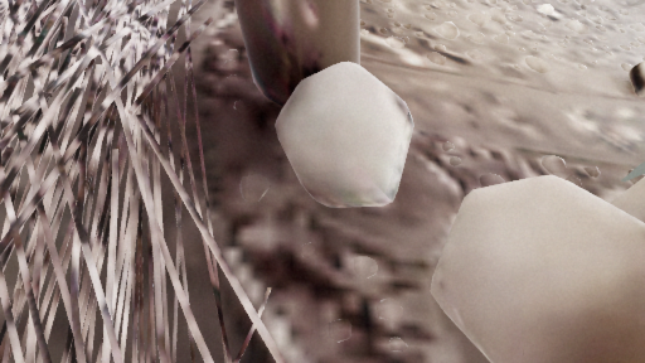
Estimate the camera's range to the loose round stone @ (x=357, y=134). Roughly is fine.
The estimated depth of the loose round stone @ (x=357, y=134) from the camera is 19 centimetres.
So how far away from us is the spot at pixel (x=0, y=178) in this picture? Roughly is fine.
The spot at pixel (x=0, y=178) appears at a camera distance of 20 centimetres.
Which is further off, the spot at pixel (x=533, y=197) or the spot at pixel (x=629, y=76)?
Depth comparison of the spot at pixel (x=533, y=197) and the spot at pixel (x=629, y=76): the farther is the spot at pixel (x=629, y=76).
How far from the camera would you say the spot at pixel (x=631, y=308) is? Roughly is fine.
The spot at pixel (x=631, y=308) appears at a camera distance of 14 centimetres.
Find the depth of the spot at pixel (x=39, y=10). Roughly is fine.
Measured from the camera, the spot at pixel (x=39, y=10) is 29 centimetres away.
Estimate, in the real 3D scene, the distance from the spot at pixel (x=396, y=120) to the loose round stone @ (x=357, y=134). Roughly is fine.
Measured point to point, the spot at pixel (x=396, y=120) and the loose round stone @ (x=357, y=134) are 2 centimetres apart.
